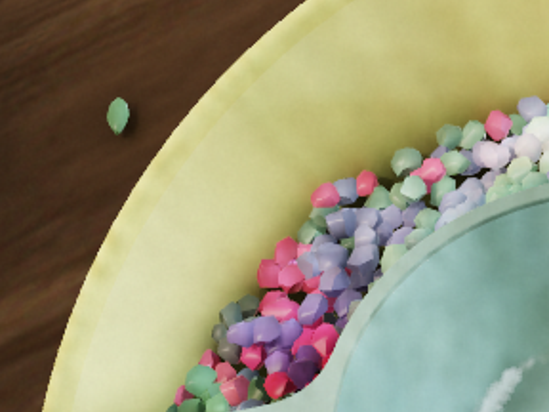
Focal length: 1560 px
Roughly how much farther back than point (439, 155) is point (71, 58)?
It's 4.4 inches deeper.

Roughly how much farther back than the gravel at (536, 138) is point (264, 0)?
It's 3.9 inches deeper.

Roughly how much farther back than point (467, 6) is point (96, 103)?
It's 4.3 inches deeper.

Roughly how much farther back than point (63, 372) is point (130, 20)?
It's 5.1 inches deeper.

Distance between point (264, 0) and the gravel at (536, 138) please
I get 4.5 inches.

what's the real distance point (96, 103) to point (439, 155)
roughly 4.8 inches

What's the distance between point (63, 372) and point (467, 6)?
My estimate is 3.4 inches.

